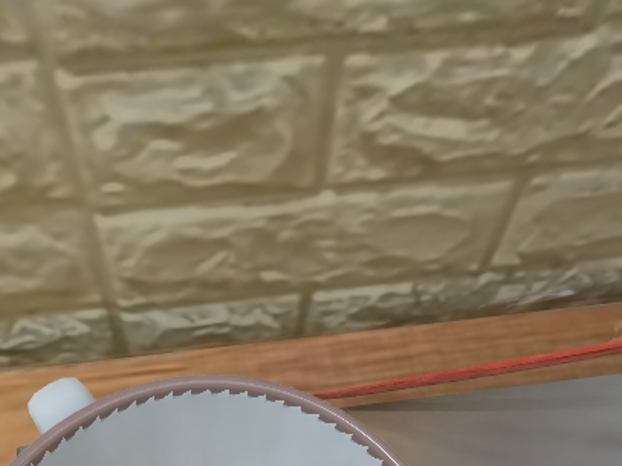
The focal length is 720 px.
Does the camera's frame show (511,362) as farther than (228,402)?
Yes

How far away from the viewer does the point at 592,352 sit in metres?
0.229

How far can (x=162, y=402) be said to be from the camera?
128mm

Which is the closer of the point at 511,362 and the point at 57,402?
the point at 57,402

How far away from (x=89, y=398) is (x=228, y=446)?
2.9cm

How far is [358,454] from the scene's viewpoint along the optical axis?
12.6 centimetres

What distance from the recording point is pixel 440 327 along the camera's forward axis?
1.266 ft

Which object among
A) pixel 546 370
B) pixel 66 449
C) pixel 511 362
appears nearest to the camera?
pixel 66 449

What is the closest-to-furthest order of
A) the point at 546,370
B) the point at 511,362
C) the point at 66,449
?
the point at 66,449 → the point at 511,362 → the point at 546,370

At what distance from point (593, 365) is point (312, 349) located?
0.144 m

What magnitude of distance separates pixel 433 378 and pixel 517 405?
43mm

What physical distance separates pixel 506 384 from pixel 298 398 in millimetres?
266

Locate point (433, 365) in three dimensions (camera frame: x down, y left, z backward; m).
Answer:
(0.068, -0.062, -0.371)

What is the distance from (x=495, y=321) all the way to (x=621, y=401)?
0.416 ft

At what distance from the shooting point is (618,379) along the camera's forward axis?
0.271 metres

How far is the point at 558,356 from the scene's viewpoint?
0.230 m

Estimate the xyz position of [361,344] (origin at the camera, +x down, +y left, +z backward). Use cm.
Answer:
(5.8, -2.6, -37.5)

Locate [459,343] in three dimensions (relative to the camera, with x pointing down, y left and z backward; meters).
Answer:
(0.058, -0.077, -0.381)

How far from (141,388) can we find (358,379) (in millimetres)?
248

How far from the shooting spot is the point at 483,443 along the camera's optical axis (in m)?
0.249

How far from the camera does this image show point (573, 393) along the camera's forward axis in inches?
10.46

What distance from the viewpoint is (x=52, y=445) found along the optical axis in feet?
0.387
